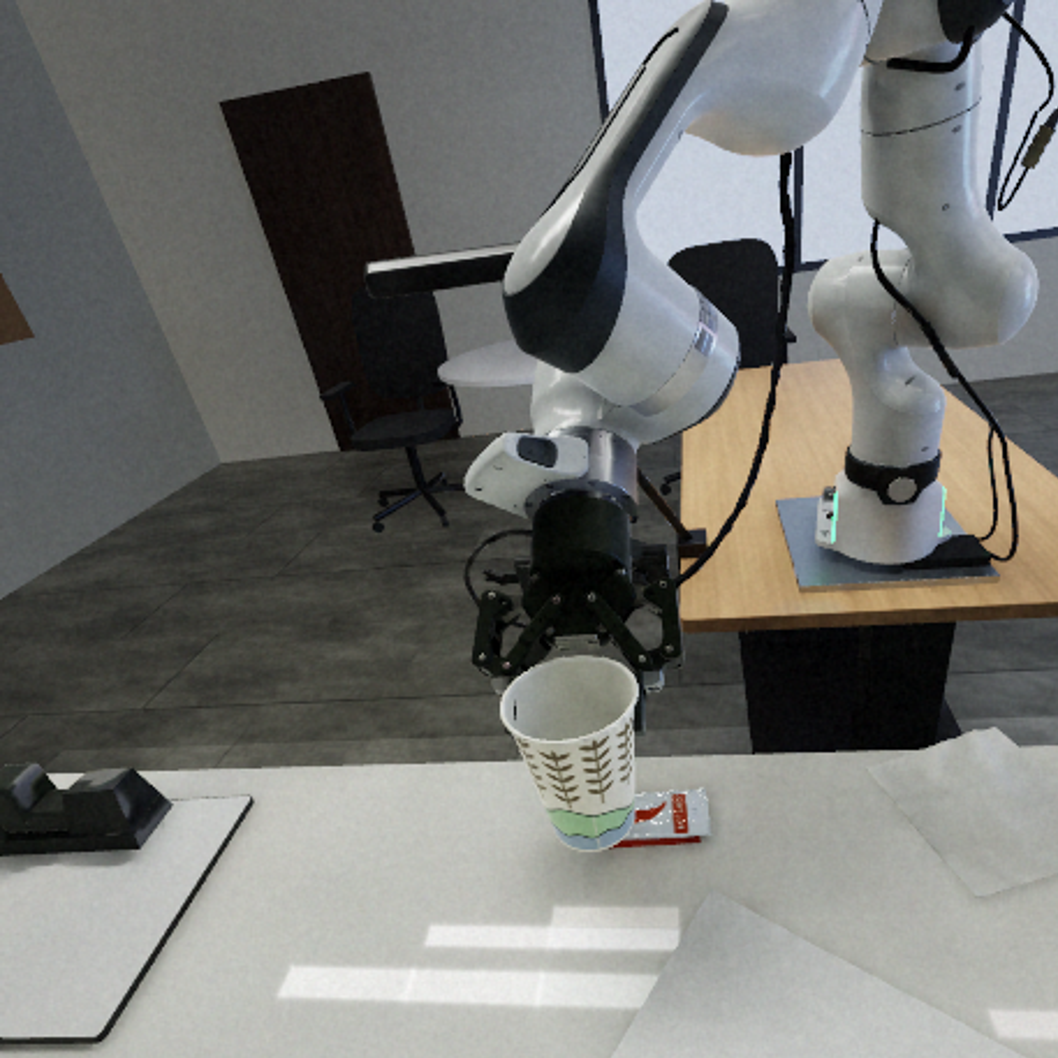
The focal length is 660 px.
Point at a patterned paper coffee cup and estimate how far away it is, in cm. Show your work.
Location: (598, 804)
Edges: (569, 655), (569, 846)
Size in the image = 846 - 655 = 191 px
Actual size ≈ 13.0 cm
Depth = focal length × actual size / size in the image = 660 × 13.0 / 191 = 44.9 cm
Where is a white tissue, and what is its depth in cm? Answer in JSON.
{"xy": [1031, 811], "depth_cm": 47.1}
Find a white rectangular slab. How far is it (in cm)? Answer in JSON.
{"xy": [52, 975], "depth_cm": 46.1}
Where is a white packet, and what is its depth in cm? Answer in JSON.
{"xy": [665, 818], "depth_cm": 49.9}
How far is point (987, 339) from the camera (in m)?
0.735
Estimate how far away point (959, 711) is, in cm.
178.7
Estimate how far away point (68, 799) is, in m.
0.542
